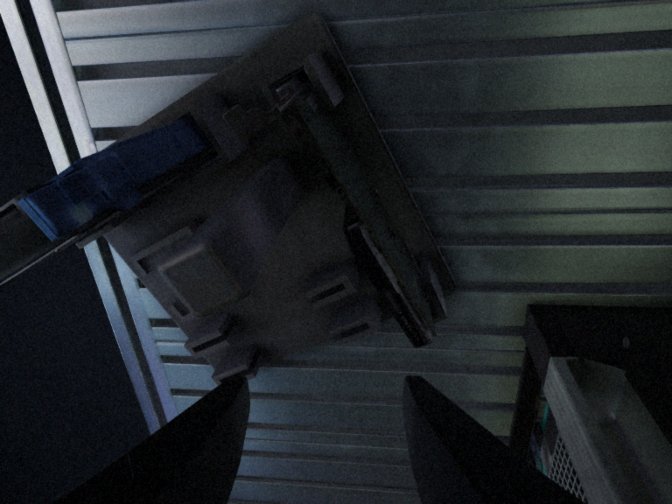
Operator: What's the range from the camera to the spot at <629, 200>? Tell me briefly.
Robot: Depth: 281 millimeters.
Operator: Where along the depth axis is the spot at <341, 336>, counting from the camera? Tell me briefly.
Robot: 321 millimeters or so.
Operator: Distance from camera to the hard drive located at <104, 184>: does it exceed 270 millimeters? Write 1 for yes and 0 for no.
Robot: 0
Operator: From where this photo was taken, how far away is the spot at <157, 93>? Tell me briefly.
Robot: Somewhere near 286 millimeters.
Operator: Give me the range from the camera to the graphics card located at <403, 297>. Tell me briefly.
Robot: I'd estimate 235 millimeters.
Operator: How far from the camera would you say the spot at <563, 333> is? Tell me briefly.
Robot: 288 millimeters.
